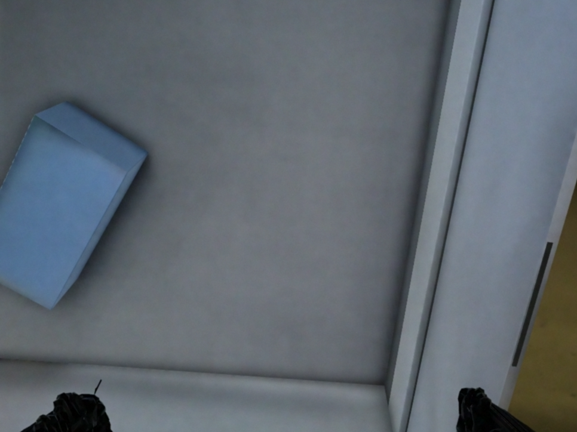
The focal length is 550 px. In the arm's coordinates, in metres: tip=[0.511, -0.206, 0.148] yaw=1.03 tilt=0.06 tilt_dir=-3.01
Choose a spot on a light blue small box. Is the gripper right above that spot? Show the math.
Light blue small box: pixel (84, 166)
Where the gripper would land: (299, 193)
Error right in the picture ≈ -0.071 m
Error up in the picture ≈ 0.017 m
Picture right, in the arm's axes = (cos(yaw), sin(yaw)) = (cos(1.03), sin(1.03)) = (0.515, 0.857)
Picture up, in the arm's axes = (-sin(yaw), cos(yaw)) = (-0.857, 0.515)
Move = error right × picture right + error up × picture up = -0.071 × (0.515, 0.857) + 0.017 × (-0.857, 0.515) = (-0.051, -0.052) m
Target = tip + move = (0.511, -0.206) + (-0.051, -0.052) = (0.460, -0.258) m
Length of the move = √((-0.051)² + (-0.052)²) = 0.073 m
Lined up (within 0.02 m)? 0.073 ≥ 0.02, so no
